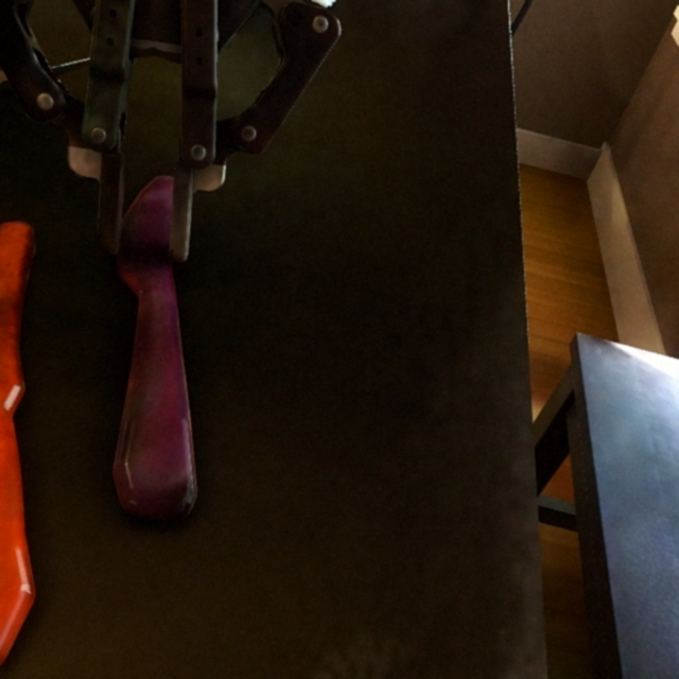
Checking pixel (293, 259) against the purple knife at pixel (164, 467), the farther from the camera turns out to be pixel (293, 259).
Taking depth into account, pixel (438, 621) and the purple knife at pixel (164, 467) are 4 in apart.
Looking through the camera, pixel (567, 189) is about 78 in away.
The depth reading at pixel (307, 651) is 7 in.
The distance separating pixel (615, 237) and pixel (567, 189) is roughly 14 in.
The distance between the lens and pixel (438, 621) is 7 in.
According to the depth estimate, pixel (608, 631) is 22 in from the camera.
